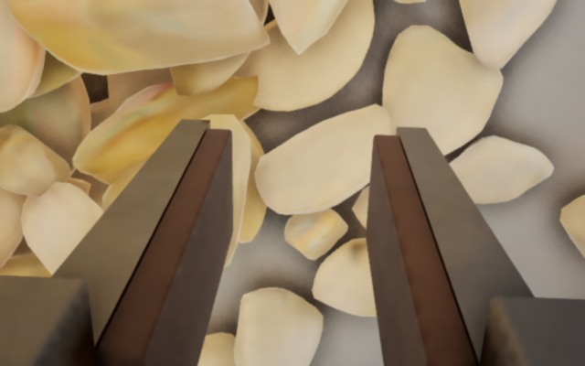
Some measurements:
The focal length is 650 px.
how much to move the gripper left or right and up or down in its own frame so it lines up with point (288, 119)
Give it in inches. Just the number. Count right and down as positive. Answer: [-0.2, 0.6]
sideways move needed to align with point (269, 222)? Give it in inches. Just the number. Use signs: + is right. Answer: -0.4
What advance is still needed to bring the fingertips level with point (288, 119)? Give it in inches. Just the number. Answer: 3.1
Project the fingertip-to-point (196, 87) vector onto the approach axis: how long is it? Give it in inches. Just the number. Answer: 2.3
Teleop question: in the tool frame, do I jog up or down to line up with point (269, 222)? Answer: down
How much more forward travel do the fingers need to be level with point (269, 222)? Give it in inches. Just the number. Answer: 3.2
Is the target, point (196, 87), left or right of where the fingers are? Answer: left
